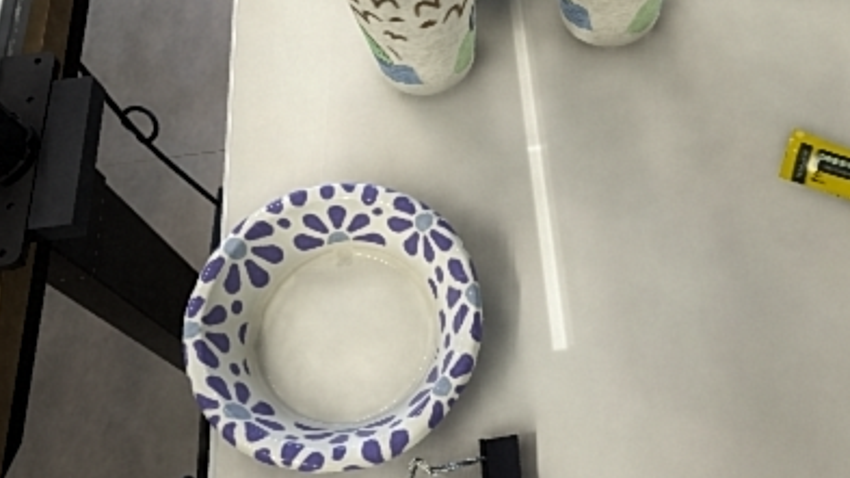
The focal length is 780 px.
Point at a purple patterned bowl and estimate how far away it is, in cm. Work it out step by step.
Position in the image: (306, 344)
Endpoints: (183, 328), (481, 328)
Size in the image = 481 - 183 = 298 px
Physical size ≈ 14.9 cm
Depth = focal length * physical size / size in the image = 780 * 14.9 / 298 = 39.0 cm
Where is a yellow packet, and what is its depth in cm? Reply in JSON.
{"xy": [807, 156], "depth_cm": 42.3}
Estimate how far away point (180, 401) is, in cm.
132.4
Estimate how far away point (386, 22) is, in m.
0.405
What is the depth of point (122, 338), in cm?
138.6
